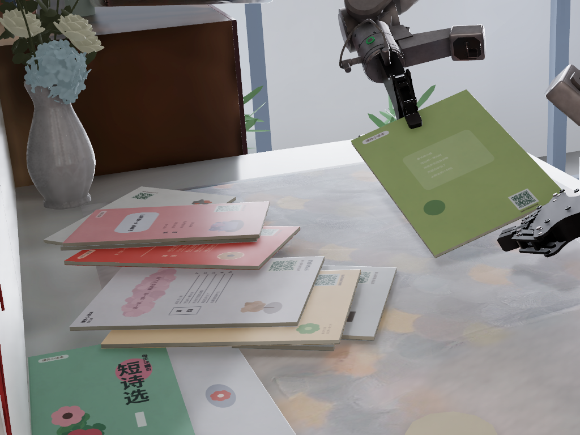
Q: Is the red book seen at x=224, y=258 farther from the camera than the vase seen at x=64, y=132?
A: Yes
B: No
A: B
Q: Compare the beige book seen at x=333, y=289 with the pink book seen at x=120, y=225: which one is closer to the camera?
A: the beige book
B: the pink book
A: A
Q: From where the camera is, is the spot at x=275, y=405 the more distant one compared to the spot at x=372, y=76?
A: Yes
B: No
A: B
Q: Give me the range from the camera to the spot at x=50, y=101.
A: 2.37 metres
B: 1.37 metres
C: 7.11 metres
D: 4.11 metres
A: B
Q: Determine whether the flower bouquet seen at x=51, y=67 is located at a distance greater than 2 metres from the camera.
A: No
B: Yes
A: A
